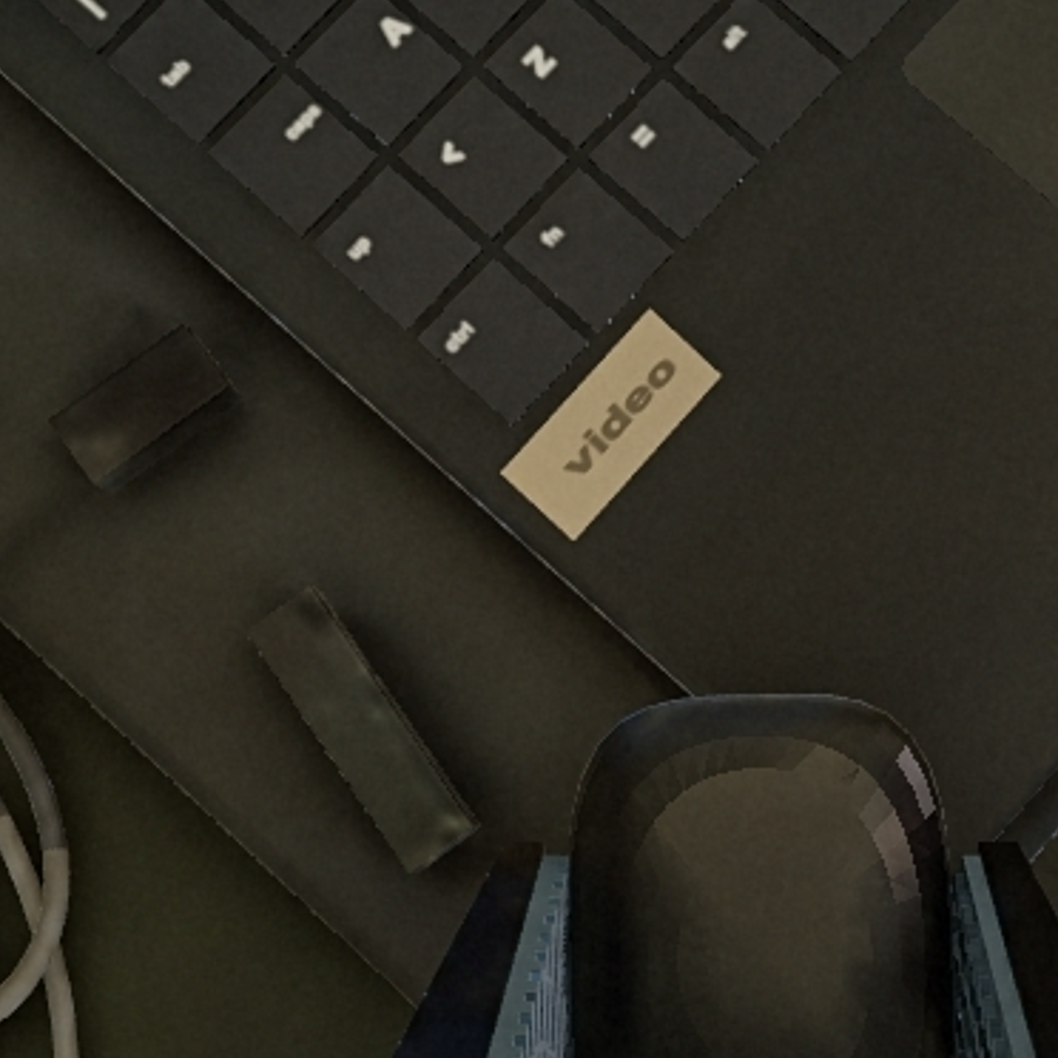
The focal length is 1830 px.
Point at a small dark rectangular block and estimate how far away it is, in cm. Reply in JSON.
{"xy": [371, 746], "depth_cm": 25.7}
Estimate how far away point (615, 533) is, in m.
0.257
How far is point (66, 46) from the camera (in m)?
0.265
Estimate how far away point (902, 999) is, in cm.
20.2
